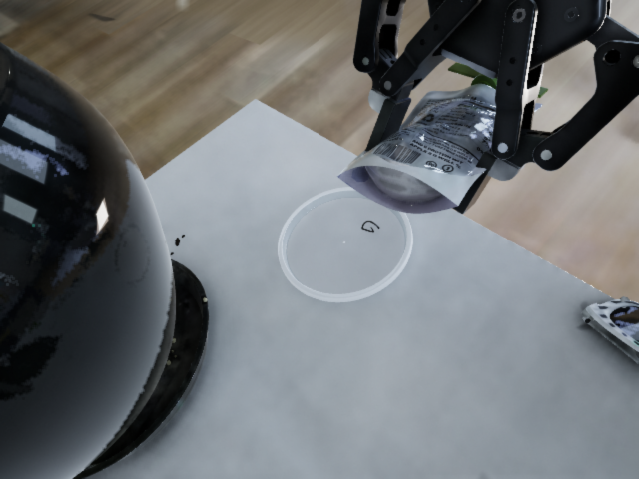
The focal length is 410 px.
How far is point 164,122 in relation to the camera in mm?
1589

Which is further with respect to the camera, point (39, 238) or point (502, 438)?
point (502, 438)

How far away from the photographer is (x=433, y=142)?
0.733 feet

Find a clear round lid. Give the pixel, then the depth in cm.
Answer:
[338, 235], 36.7 cm

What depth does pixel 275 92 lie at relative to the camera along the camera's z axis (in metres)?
1.55

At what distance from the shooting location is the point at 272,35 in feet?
5.89

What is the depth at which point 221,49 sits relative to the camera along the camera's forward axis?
1821 mm

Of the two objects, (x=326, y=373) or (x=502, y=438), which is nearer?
(x=502, y=438)

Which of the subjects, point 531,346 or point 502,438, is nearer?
point 502,438

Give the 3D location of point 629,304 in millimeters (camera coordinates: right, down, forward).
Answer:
(208, 44, 277)

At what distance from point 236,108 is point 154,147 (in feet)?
1.09

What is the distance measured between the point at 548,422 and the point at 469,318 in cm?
7.9

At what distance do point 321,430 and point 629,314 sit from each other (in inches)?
8.51

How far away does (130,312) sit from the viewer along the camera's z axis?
0.658 ft

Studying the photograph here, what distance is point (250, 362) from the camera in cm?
31.7

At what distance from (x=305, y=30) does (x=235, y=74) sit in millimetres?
365

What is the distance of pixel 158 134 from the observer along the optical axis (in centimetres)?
155.2

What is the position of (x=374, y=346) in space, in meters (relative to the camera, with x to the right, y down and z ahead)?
(0.041, 0.079, 0.304)
